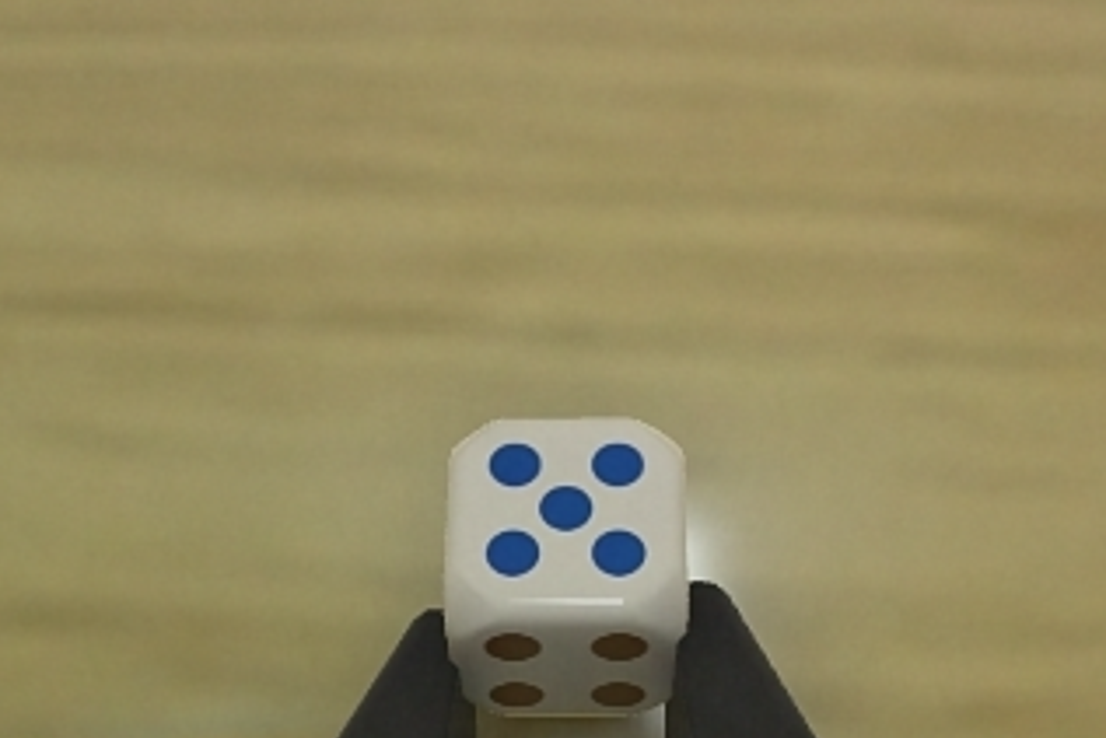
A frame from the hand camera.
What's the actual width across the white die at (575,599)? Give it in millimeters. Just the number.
14
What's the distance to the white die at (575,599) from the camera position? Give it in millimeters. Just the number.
102
